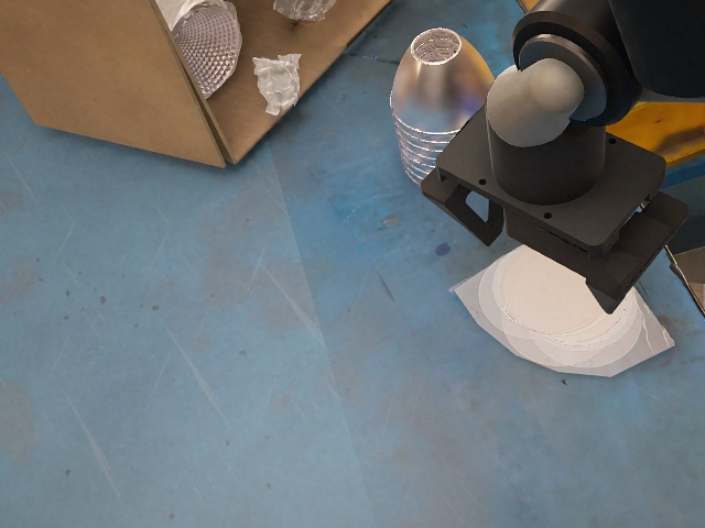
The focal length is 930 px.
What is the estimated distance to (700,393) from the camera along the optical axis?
0.529 metres

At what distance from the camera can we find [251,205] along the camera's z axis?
669 millimetres

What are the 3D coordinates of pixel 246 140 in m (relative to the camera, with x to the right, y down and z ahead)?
(-0.079, -0.092, 0.687)

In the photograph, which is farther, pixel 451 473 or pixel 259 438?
pixel 259 438

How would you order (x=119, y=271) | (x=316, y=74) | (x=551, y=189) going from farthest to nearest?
(x=316, y=74)
(x=119, y=271)
(x=551, y=189)

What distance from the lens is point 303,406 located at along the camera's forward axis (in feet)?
1.869

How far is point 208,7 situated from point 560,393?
0.368 meters

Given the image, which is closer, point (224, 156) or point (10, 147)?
point (224, 156)

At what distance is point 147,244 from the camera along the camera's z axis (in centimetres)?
66.6

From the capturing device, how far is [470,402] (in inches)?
21.70

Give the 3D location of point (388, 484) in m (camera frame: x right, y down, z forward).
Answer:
(0.020, 0.126, 0.532)

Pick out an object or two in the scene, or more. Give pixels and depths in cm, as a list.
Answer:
- white disc (500, 305): 56.9 cm

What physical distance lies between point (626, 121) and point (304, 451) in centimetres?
66.0

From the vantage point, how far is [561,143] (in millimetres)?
426

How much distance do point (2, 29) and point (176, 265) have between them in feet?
0.659

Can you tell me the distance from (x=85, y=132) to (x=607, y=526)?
47.0 cm

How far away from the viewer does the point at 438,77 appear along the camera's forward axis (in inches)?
22.47

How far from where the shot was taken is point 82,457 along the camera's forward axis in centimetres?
57.8
